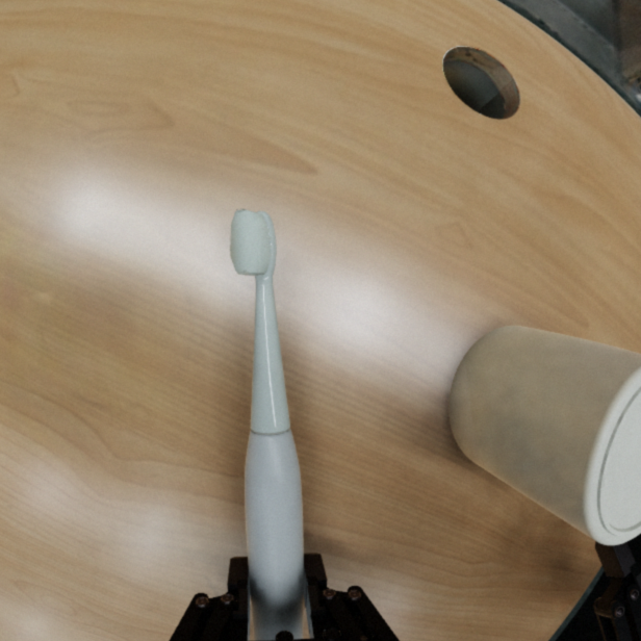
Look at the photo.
closer: the white cup at (604,476) or the white electric toothbrush at (274,510)	the white cup
point (275,100) camera distance	17.5cm
closer to viewer point (95,633) vs point (539,73)	point (95,633)
point (270,589) or point (150,411) nearer camera	point (270,589)
est. distance the white cup at (604,476) to point (270,589)	13.0cm
point (173,186) camera depth	16.9cm
